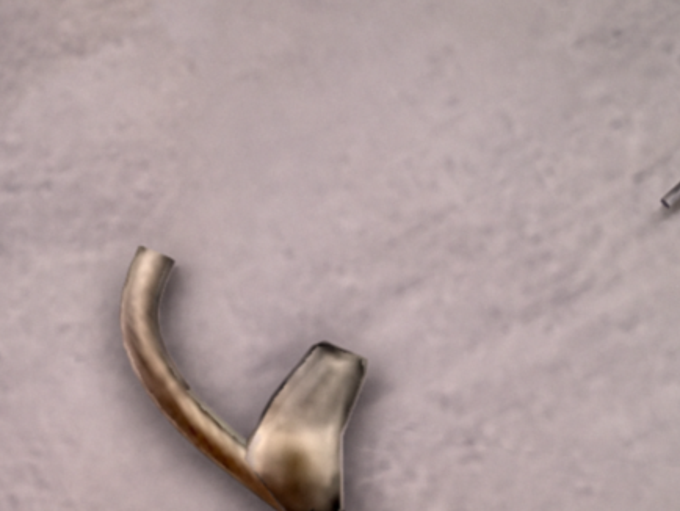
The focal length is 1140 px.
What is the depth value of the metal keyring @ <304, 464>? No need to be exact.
About 10 centimetres from the camera.
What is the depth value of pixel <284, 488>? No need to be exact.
About 10 centimetres from the camera.
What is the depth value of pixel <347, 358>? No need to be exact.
About 10 centimetres from the camera.
